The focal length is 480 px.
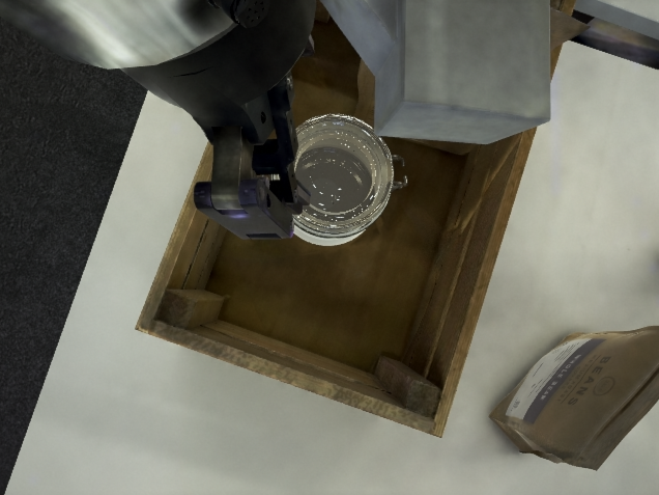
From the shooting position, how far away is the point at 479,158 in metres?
0.44

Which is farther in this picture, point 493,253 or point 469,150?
point 469,150

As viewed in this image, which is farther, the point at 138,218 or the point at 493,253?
the point at 138,218

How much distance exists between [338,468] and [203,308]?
0.21 metres

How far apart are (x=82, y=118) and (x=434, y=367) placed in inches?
45.65

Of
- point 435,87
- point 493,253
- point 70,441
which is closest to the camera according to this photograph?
point 435,87

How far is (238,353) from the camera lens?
32.0 centimetres

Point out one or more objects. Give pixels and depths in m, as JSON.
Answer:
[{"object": "brown paper bag", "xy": [575, 406], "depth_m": 0.350}]

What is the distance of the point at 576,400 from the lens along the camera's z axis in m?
0.36

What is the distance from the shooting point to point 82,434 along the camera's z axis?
438 mm

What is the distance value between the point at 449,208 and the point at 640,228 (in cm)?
20.6

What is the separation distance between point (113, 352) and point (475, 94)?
0.43 m

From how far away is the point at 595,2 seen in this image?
1.656 ft

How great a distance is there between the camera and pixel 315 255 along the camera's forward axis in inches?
18.22

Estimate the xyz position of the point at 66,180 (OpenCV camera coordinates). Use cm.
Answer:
(-64.5, -16.5, 117.5)

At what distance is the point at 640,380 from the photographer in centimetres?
31.8

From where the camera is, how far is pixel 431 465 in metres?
0.46

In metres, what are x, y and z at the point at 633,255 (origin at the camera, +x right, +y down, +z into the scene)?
(0.314, 0.009, 0.494)
